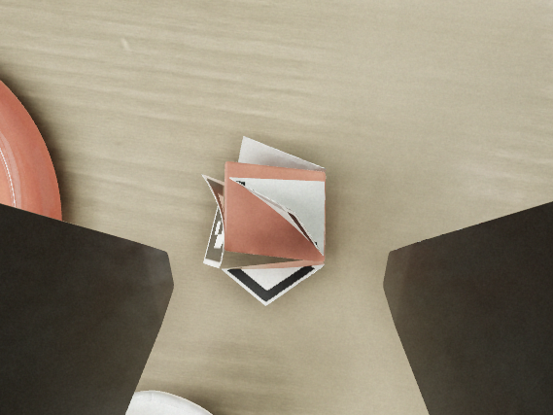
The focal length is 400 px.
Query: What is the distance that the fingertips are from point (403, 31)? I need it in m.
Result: 0.099 m
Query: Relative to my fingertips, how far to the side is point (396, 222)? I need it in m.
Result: right 0.041 m
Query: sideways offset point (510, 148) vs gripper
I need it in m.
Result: right 0.080 m
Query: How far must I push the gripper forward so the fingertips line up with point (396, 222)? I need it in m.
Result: 0.039 m
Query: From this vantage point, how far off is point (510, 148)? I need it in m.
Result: 0.141 m
